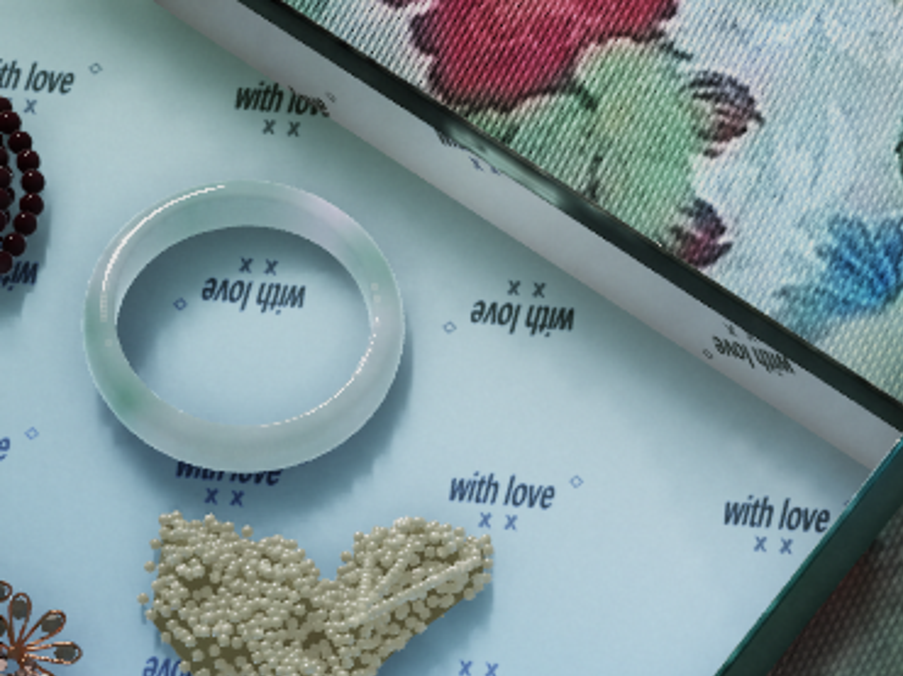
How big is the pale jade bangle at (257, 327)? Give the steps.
Actual size ≈ 7.1 cm
Edge pixels: (82, 327), (404, 327)
Size in the image = 404 - 82 = 322 px
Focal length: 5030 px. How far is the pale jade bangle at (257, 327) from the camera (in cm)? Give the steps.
Distance from the camera = focal length × actual size / size in the image = 5030 × 7.1 / 322 = 110.9 cm
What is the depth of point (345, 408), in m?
1.11
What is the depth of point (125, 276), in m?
1.12
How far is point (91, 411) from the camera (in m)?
1.12
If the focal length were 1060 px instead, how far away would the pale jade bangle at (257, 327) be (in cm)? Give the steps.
Distance from the camera = focal length × actual size / size in the image = 1060 × 7.1 / 322 = 23.4 cm
